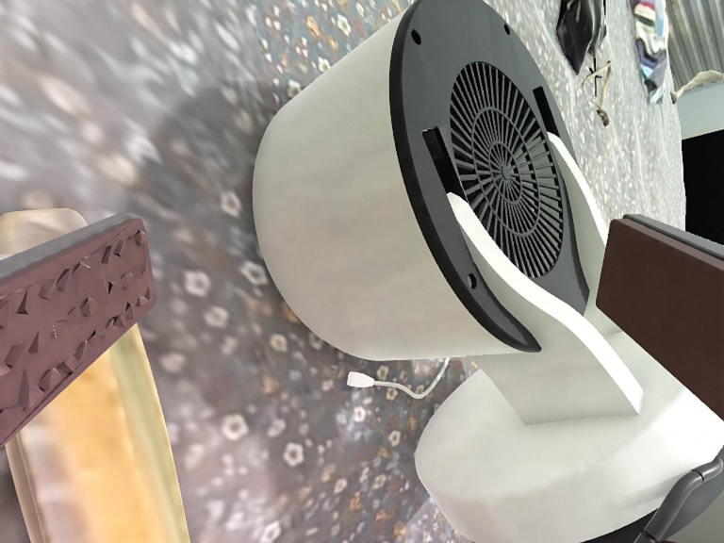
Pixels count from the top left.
* **estimated depth of the black appliance cord at (669, 506):** 19.9 centimeters
* **range the spot at pixel (74, 237) to the black appliance cord at (669, 506):** 24.4 centimeters
* **Euclidean distance the spot at pixel (620, 478) to the spot at pixel (485, 244):** 12.4 centimeters
* **the spot at pixel (74, 237) or the spot at pixel (541, 339) farther away:** The spot at pixel (541, 339)
* **line length the spot at pixel (132, 457) to the spot at pixel (567, 156):** 30.3 centimeters
* **the spot at pixel (567, 156) depth:** 31.0 centimeters
* **the spot at pixel (541, 339)–the spot at pixel (394, 223) distance:** 9.9 centimeters
* **lens-to-spot at pixel (620, 478) distance:** 21.0 centimeters
